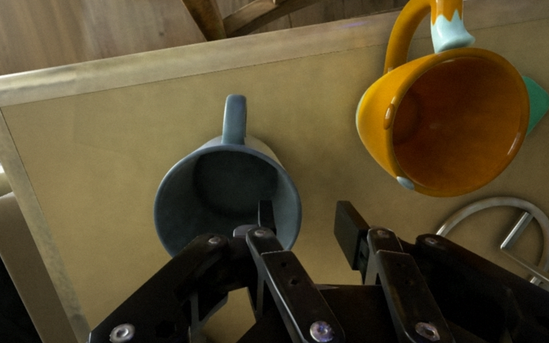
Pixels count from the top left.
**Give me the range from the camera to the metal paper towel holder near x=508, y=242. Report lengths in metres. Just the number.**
0.289

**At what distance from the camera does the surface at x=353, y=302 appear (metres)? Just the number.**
0.089

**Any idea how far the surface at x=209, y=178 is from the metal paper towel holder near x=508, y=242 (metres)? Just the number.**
0.292

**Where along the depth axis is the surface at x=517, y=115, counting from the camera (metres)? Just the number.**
0.175

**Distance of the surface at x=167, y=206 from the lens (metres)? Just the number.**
0.189

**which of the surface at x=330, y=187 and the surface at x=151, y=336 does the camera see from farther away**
surface at x=330, y=187

